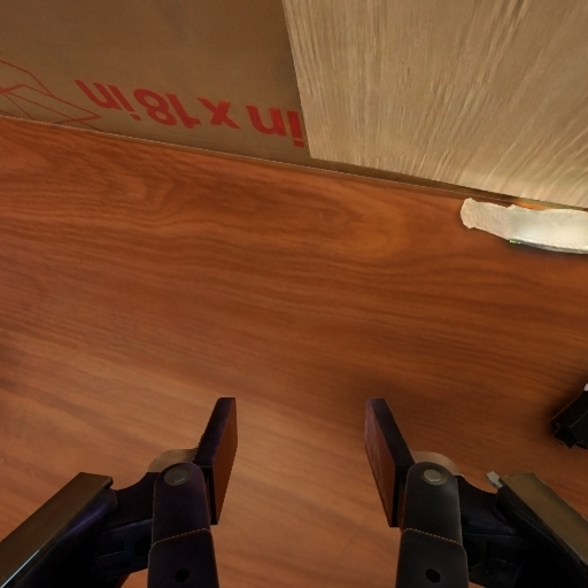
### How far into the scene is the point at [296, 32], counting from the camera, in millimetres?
162 mm.

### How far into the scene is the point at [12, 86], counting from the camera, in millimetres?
274 mm.

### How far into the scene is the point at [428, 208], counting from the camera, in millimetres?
231 mm.

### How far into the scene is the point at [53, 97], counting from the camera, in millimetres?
272 mm.

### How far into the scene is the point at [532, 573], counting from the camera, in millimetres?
86 mm.

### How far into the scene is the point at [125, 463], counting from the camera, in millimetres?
222 mm.

